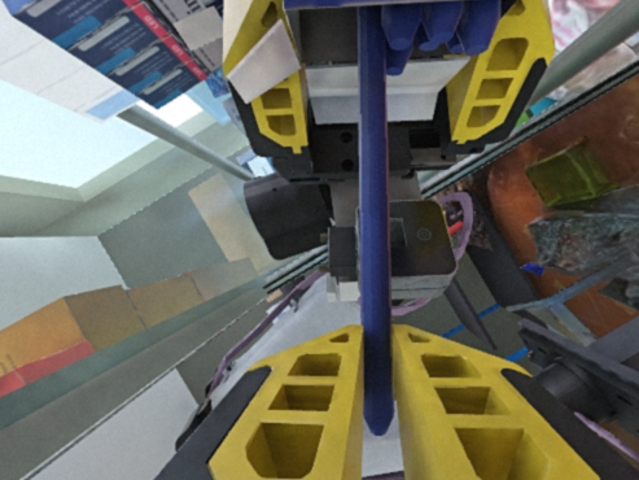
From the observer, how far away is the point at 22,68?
27.7 centimetres

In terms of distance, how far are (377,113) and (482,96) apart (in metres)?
0.053

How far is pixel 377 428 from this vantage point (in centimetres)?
8.5

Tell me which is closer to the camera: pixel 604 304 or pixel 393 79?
pixel 393 79

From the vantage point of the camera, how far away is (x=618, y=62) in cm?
35.7

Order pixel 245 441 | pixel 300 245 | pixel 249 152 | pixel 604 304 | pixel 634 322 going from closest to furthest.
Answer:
pixel 245 441
pixel 300 245
pixel 634 322
pixel 249 152
pixel 604 304

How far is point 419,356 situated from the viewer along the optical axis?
65 mm

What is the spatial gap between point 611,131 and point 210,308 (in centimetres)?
132.7

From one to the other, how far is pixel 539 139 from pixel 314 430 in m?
1.564

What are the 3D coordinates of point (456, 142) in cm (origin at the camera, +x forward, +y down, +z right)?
(11.7, -4.4, 6.2)

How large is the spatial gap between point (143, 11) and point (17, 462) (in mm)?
330

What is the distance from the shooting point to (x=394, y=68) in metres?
0.082

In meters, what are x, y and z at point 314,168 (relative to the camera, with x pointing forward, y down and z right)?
(0.142, -0.037, -0.001)

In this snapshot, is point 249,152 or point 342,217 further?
point 249,152

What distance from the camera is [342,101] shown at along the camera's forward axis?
4.72 inches

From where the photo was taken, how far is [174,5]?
0.273 m

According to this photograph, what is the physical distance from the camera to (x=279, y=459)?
52 millimetres
